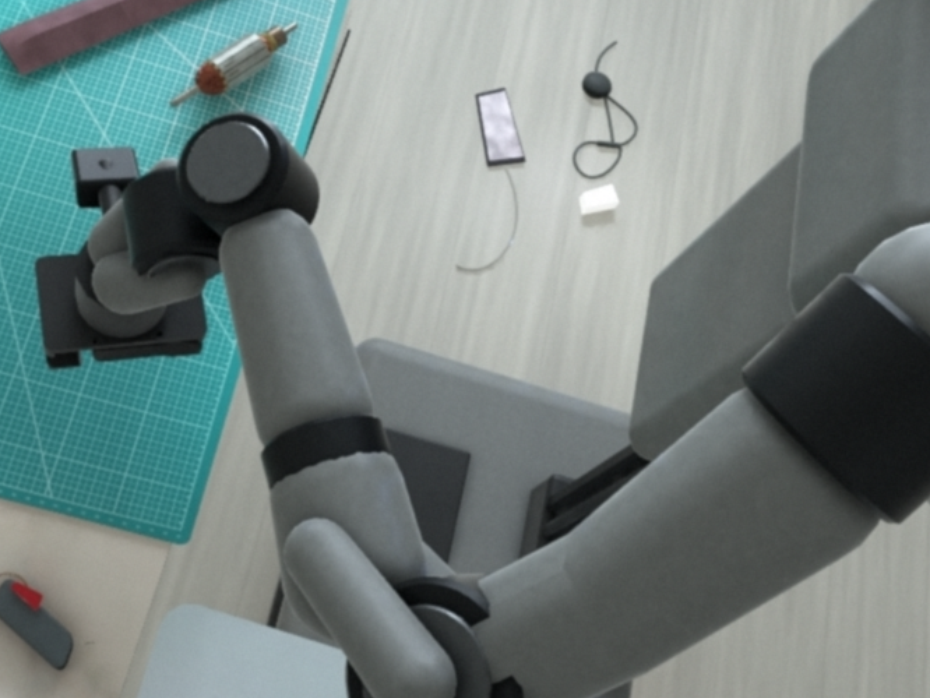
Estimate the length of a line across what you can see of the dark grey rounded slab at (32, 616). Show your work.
Actual size ≈ 6.7 cm
Opposite edges: (0, 587), (71, 652)
Size in the image = √((71 − 0)² + (652 − 587)²) = 96 px
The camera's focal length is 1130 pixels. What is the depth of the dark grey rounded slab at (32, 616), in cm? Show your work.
Depth = focal length × actual size / size in the image = 1130 × 6.7 / 96 = 78.9 cm
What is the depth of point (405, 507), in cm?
55.1
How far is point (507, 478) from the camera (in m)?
1.519
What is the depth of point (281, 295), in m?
0.571
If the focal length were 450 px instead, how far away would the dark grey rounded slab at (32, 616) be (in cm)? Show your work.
Depth = focal length × actual size / size in the image = 450 × 6.7 / 96 = 31.4 cm
